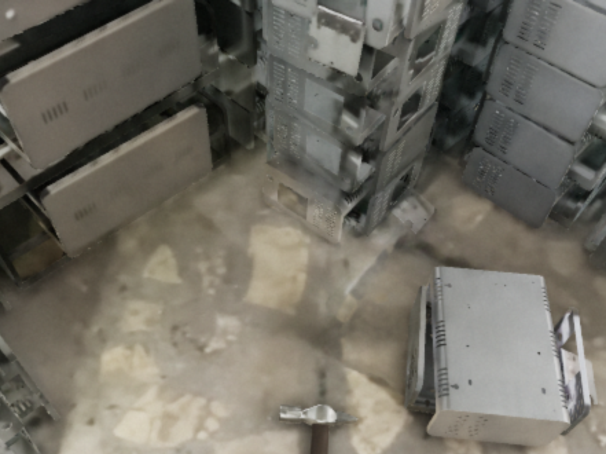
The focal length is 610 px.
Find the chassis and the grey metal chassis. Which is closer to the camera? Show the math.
Chassis: at (551, 96), depth ≈ 101.7 cm
Grey metal chassis: at (515, 412), depth ≈ 87.4 cm
Comparison: 87.4 < 101.7
Closer: grey metal chassis
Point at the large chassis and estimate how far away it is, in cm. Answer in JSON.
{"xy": [70, 107], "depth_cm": 84.1}
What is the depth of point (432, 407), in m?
0.997
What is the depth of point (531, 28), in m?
0.969
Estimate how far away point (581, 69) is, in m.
0.949
